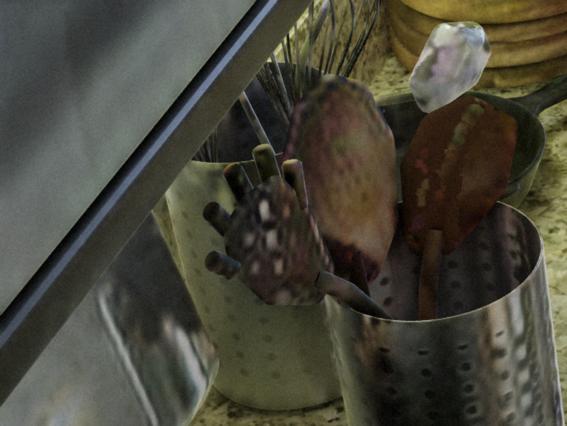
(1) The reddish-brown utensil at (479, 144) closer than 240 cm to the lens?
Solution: yes
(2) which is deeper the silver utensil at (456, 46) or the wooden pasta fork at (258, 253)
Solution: The silver utensil, by depth.
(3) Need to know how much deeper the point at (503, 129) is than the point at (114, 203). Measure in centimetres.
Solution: Estimated 59.6 cm.
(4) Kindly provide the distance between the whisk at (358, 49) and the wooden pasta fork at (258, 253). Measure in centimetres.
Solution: The distance is about 25.7 cm.
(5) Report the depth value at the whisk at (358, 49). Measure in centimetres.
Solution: 122.1 cm.
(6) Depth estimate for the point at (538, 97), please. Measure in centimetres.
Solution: Somewhere near 148.8 cm.
